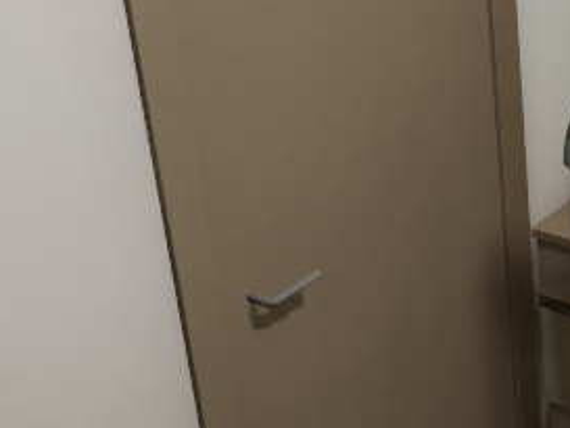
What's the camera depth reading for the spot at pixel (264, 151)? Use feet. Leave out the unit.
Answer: 8.9
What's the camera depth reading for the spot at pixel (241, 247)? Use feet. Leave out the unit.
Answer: 9.0
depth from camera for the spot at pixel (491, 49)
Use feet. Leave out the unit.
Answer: 10.3
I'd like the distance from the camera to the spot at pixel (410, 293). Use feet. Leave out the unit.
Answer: 10.3
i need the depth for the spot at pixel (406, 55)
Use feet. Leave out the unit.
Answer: 9.7
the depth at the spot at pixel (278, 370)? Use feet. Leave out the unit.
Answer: 9.5
